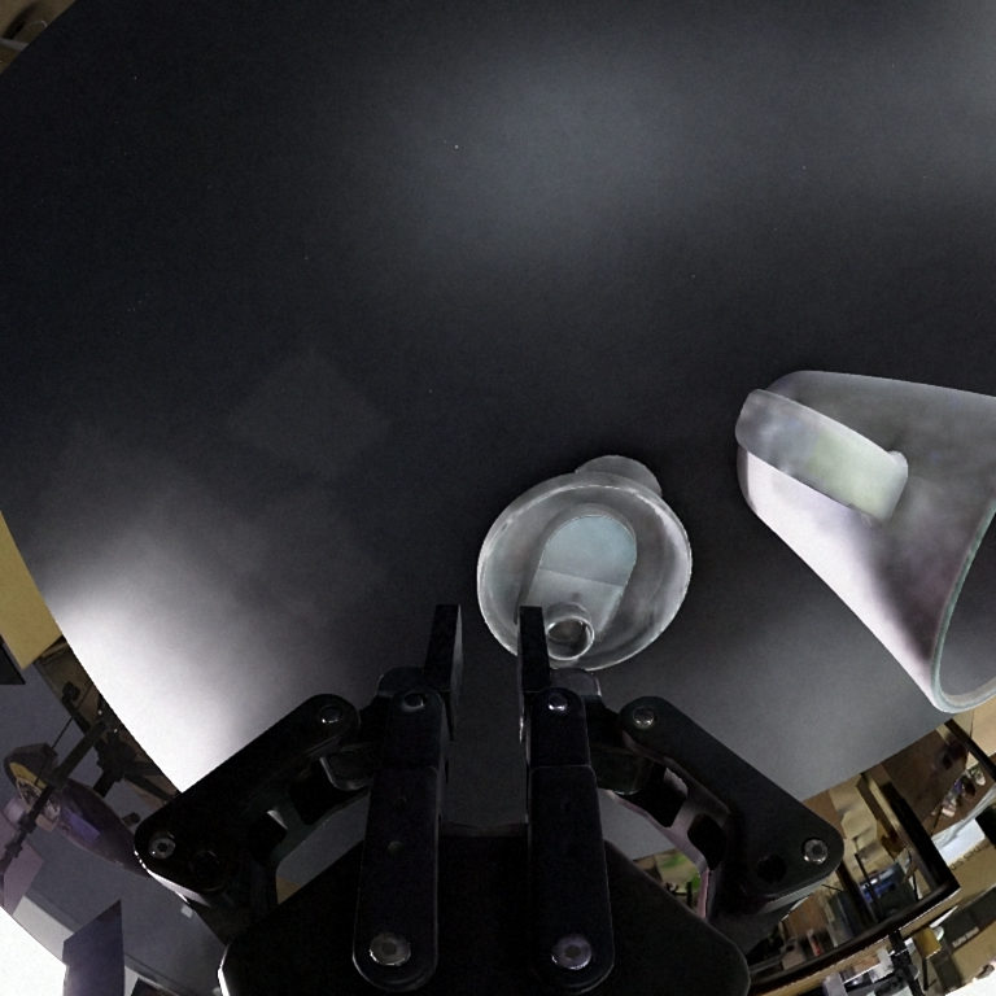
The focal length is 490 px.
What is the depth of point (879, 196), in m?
0.143
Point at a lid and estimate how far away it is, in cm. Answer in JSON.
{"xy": [617, 563], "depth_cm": 19.2}
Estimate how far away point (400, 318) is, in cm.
16.8
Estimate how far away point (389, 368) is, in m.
0.175
